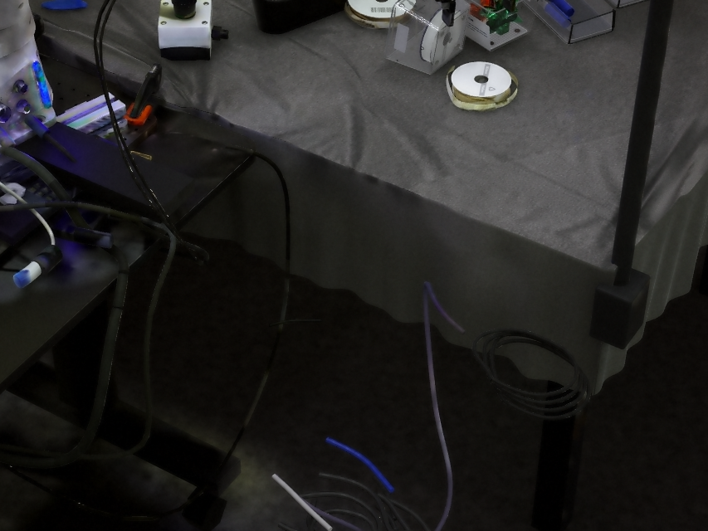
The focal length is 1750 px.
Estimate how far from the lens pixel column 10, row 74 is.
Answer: Depth: 2.18m.
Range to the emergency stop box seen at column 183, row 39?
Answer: Somewhere near 2.45m.
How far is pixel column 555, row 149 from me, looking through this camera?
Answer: 2.33m from the camera.
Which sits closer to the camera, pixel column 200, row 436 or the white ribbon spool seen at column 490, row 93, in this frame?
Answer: Going with the white ribbon spool seen at column 490, row 93.
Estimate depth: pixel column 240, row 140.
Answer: Roughly 2.34m from the viewpoint.
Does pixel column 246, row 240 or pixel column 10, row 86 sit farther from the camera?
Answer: Pixel column 246, row 240 is further.
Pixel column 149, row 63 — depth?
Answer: It's 2.47m away.
